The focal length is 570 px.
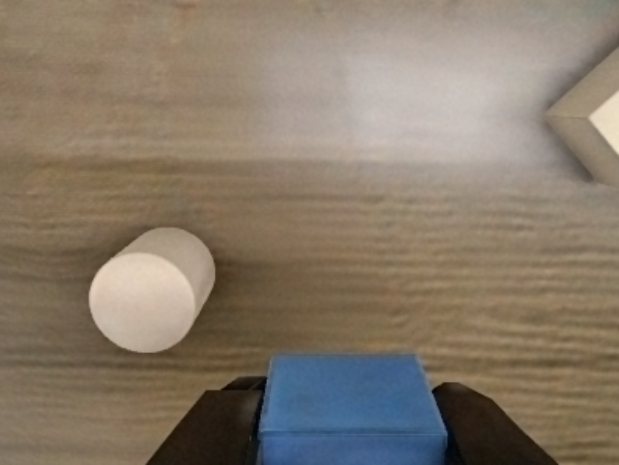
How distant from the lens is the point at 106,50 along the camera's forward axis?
6.65 inches

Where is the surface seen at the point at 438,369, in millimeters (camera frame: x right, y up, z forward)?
(43, -46, 190)

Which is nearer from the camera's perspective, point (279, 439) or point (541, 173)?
point (279, 439)

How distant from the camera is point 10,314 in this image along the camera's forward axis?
18.8 cm

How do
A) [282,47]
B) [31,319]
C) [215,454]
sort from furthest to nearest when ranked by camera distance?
[31,319]
[282,47]
[215,454]

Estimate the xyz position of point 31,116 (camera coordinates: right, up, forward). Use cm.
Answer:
(-8.3, 3.5, 17.4)

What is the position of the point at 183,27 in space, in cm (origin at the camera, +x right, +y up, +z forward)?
(-3.6, 5.9, 16.7)

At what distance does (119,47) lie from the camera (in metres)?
0.169

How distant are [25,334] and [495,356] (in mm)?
156

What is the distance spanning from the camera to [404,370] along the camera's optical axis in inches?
4.34

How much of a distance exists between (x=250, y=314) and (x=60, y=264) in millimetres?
63

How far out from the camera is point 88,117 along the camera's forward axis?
173 millimetres

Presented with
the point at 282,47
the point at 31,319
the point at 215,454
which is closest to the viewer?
the point at 215,454

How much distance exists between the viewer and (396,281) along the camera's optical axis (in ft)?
0.602

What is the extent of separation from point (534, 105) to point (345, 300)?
3.26 inches

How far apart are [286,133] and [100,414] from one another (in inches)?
4.53

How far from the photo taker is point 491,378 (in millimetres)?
191

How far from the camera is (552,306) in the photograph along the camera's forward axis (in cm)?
18.5

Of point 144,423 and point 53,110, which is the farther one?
point 144,423

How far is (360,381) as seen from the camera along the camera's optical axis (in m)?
0.106

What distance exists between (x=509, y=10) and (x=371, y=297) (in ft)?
0.310
